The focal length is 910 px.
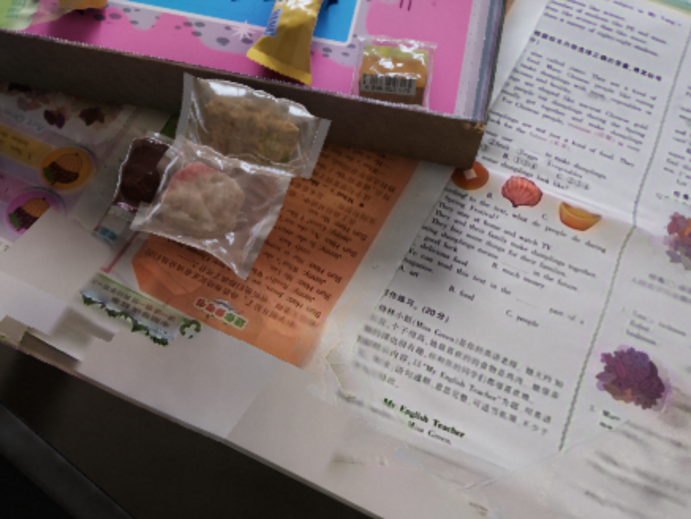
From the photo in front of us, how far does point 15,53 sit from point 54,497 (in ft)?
1.94

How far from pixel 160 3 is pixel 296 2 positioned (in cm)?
7.9

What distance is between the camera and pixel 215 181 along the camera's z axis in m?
0.43

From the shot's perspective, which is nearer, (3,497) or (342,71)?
(342,71)

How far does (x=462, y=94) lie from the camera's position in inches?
19.36

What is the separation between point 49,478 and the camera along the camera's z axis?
3.056ft

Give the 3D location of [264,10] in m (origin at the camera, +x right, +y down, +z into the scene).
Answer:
(-0.045, -0.139, 0.506)

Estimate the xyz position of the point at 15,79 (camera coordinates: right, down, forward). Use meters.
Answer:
(-0.175, -0.095, 0.480)

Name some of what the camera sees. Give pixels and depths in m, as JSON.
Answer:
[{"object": "yellow stick packet", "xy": [285, 43], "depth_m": 0.476}, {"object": "clear packet", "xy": [228, 198], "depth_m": 0.420}, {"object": "cardboard box lid", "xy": [138, 70], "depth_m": 0.453}]

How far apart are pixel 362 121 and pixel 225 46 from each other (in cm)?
9.5

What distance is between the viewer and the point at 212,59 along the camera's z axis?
1.600 ft

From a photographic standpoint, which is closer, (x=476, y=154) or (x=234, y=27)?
(x=476, y=154)

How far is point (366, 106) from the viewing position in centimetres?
44.4

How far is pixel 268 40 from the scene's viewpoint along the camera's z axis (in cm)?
47.5

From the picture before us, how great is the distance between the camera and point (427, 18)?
20.11 inches

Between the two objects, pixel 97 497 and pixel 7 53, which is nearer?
pixel 7 53

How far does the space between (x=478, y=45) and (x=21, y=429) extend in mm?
688

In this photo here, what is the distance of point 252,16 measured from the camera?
0.50m
